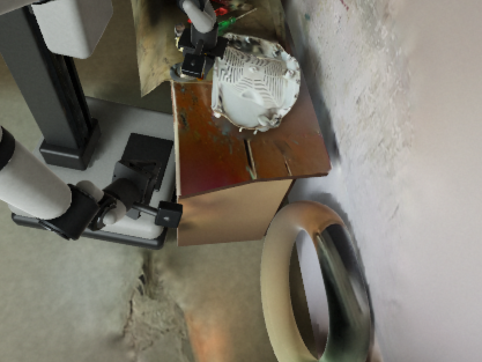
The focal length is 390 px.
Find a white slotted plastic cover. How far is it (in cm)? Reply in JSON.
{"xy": [244, 75], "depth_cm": 102.1}
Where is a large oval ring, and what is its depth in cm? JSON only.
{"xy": [345, 340], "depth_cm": 84.7}
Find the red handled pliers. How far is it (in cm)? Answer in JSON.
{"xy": [223, 9], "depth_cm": 120.6}
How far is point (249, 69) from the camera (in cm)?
103.2
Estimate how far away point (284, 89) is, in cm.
103.5
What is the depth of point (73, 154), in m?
1.18
